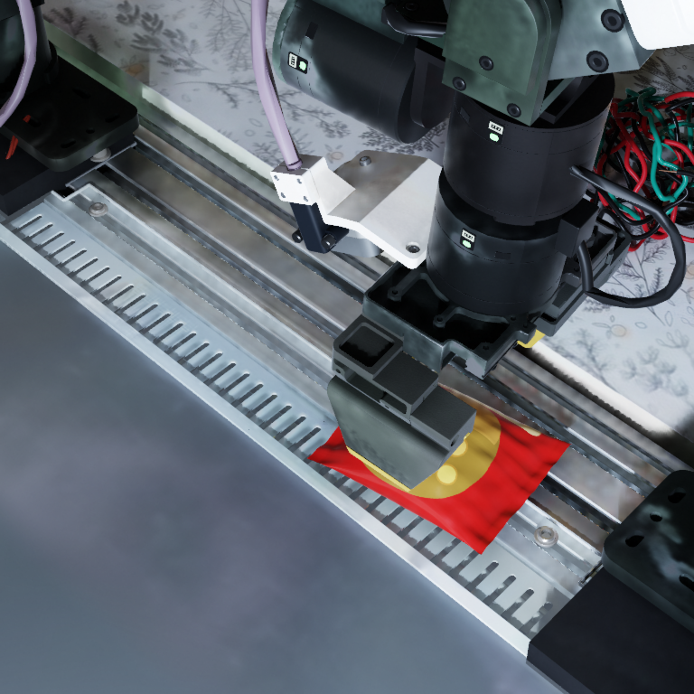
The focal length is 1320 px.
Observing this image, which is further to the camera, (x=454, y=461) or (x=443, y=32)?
(x=454, y=461)

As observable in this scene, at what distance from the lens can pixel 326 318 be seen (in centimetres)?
76.1

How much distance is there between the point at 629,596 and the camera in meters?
0.611

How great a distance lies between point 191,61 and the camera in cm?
92.7

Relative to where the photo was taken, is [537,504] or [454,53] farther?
[537,504]

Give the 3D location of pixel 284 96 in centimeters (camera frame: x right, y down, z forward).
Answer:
(-4.3, -17.0, 89.9)

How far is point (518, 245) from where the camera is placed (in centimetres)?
50.9

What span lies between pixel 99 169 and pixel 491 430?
340 mm

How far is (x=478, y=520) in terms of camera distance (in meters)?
0.642

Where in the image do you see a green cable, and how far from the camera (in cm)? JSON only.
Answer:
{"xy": [645, 92], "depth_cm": 79.7}

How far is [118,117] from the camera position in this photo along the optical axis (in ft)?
2.780

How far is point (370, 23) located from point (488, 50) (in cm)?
8.0

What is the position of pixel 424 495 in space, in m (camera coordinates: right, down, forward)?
(0.038, 0.073, 0.647)

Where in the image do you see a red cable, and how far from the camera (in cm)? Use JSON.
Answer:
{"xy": [644, 169], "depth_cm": 77.5}

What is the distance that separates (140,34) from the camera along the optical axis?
951 millimetres

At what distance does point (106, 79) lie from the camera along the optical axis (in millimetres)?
948

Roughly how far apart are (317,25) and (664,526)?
29.1 cm

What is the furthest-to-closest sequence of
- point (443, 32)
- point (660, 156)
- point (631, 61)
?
point (660, 156), point (443, 32), point (631, 61)

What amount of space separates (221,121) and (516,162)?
43.9 centimetres
